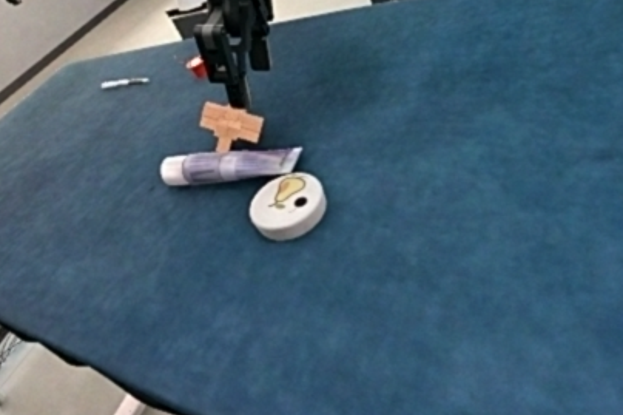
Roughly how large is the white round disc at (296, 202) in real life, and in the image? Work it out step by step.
Real size ≈ 6.9 cm
Endpoints: (254, 223), (322, 190)
Size in the image = √((322 − 254)² + (223 − 190)²) = 76 px
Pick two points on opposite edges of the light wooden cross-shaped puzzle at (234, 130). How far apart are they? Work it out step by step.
Real size ≈ 7.1 cm
Endpoints: (200, 122), (258, 136)
Size in the image = √((258 − 200)² + (136 − 122)²) = 60 px
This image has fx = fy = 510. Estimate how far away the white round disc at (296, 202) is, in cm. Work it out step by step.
Depth = focal length × real size / size in the image = 510 × 6.9 / 76 = 46.3 cm
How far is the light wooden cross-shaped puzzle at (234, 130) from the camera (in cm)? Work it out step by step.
Depth = focal length × real size / size in the image = 510 × 7.1 / 60 = 60.4 cm
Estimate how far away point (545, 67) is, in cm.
49.3
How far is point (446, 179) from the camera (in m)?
0.435
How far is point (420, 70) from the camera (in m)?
0.582
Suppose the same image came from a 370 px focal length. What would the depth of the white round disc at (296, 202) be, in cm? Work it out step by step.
Depth = focal length × real size / size in the image = 370 × 6.9 / 76 = 33.6 cm
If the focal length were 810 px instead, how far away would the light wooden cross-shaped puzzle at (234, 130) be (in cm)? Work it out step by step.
Depth = focal length × real size / size in the image = 810 × 7.1 / 60 = 95.8 cm
